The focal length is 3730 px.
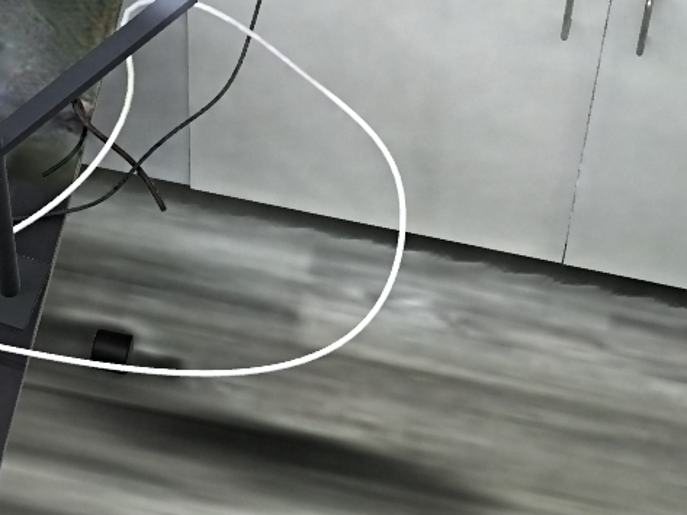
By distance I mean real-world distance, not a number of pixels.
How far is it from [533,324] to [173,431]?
0.46m

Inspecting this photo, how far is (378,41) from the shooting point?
4.06 meters

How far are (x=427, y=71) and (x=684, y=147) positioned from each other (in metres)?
0.30

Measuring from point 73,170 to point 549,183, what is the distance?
0.73 metres

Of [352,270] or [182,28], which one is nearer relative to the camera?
[182,28]

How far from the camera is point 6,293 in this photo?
3657 millimetres

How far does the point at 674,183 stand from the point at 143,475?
2.403 feet

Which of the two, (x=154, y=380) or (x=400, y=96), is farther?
(x=154, y=380)

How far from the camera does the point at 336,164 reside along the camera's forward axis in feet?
14.22

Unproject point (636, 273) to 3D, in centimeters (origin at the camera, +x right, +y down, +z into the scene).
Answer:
(34.7, 1.9, 441.7)

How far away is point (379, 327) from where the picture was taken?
4.52 meters

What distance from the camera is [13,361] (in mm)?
3646

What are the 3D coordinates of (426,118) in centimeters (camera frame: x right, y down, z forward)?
(9.3, -15.6, 419.0)

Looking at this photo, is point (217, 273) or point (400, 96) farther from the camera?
point (217, 273)

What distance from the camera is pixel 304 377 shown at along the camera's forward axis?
448.4 centimetres

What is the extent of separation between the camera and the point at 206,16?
409.0cm

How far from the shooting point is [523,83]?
4074 millimetres

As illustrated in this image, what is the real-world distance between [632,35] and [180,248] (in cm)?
83.0

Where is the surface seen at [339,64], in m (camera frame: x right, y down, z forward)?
(-0.005, -0.213, 4.123)

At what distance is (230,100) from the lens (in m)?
4.25

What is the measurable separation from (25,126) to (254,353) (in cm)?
113.0
